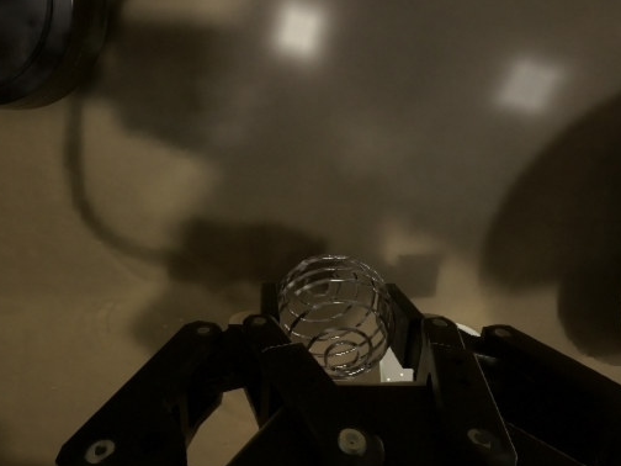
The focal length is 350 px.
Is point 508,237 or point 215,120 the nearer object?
point 215,120

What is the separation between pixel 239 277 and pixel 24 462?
0.235 m

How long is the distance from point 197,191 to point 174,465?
125 mm

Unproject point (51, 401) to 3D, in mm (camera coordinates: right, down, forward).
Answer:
(-174, 113, 213)

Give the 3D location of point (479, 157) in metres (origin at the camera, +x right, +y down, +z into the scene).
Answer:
(0.080, -0.036, 0.176)

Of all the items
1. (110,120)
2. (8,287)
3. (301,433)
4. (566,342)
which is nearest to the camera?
(301,433)

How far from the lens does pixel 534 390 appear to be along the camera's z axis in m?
0.116

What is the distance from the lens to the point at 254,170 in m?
0.165

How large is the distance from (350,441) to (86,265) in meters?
0.170

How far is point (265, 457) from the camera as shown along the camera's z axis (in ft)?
0.224

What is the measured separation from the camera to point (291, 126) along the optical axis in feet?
0.522

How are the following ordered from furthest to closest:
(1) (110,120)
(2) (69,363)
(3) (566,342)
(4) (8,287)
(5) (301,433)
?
1. (3) (566,342)
2. (2) (69,363)
3. (4) (8,287)
4. (1) (110,120)
5. (5) (301,433)

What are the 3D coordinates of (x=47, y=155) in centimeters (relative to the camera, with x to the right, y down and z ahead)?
(-12.2, -3.6, 15.1)

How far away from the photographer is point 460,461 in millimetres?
67

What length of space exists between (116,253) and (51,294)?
0.160 feet

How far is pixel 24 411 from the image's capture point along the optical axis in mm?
215

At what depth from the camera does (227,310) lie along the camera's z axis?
19.8 centimetres

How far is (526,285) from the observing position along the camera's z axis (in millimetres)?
212

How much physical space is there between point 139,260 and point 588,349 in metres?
0.283

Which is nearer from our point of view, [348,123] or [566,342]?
[348,123]

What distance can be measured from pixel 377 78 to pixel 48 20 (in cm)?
12.5

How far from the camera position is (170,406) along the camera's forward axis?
0.082m

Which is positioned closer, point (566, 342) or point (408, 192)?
point (408, 192)
